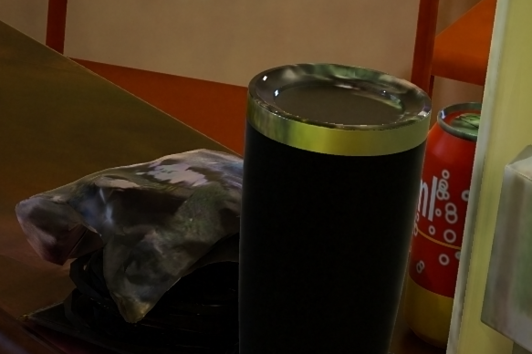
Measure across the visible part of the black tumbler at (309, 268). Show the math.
Physical span ≈ 8.1 cm
Endpoints: (239, 262), (404, 278)
Apparent span = √((404 − 239)² + (278 − 262)²) = 166 px
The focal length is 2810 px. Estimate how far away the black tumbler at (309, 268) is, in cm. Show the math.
Depth = focal length × physical span ÷ apparent span = 2810 × 8.1 ÷ 166 = 137.1 cm
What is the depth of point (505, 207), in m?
1.42
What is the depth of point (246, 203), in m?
1.36
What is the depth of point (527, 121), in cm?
142.5
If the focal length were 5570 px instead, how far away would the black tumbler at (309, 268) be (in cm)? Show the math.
Depth = focal length × physical span ÷ apparent span = 5570 × 8.1 ÷ 166 = 271.8 cm
